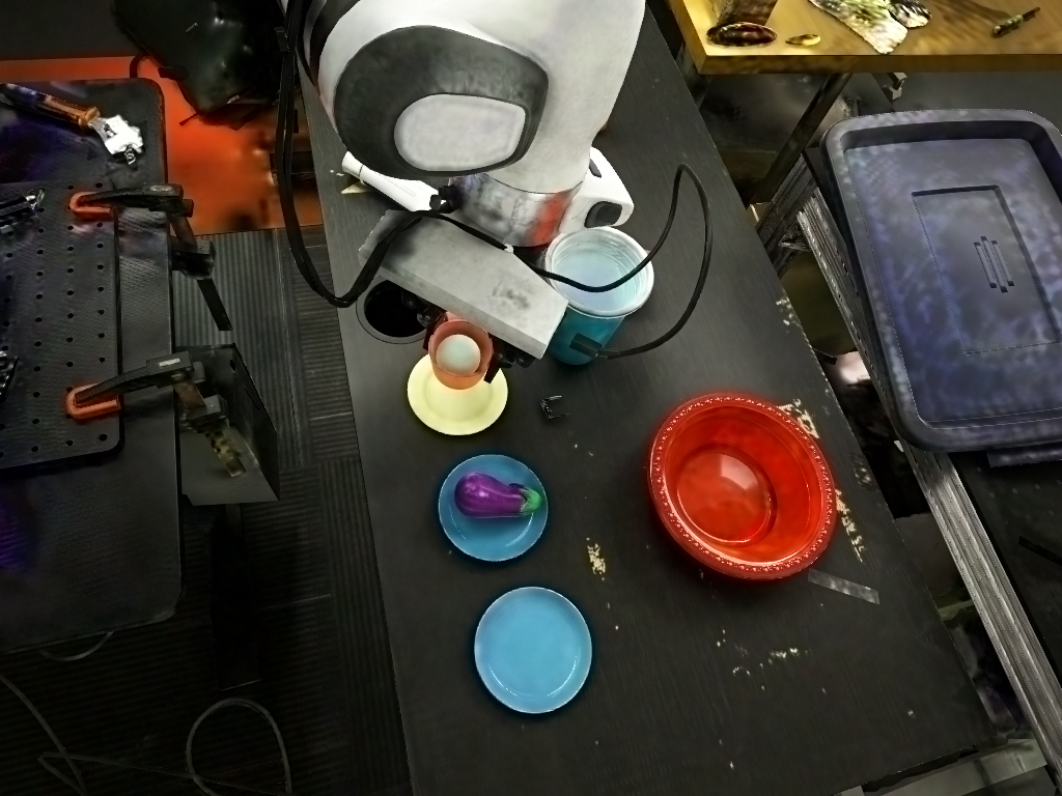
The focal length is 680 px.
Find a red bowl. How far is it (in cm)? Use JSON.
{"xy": [755, 480], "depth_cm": 67.3}
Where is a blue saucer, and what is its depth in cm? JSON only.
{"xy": [511, 664], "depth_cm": 56.2}
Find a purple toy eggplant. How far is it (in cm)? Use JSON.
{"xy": [510, 499], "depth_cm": 59.3}
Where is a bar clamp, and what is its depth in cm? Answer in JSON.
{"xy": [165, 195], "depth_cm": 65.6}
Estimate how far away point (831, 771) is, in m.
0.566
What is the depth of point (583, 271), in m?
0.673
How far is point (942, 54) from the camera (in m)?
1.002
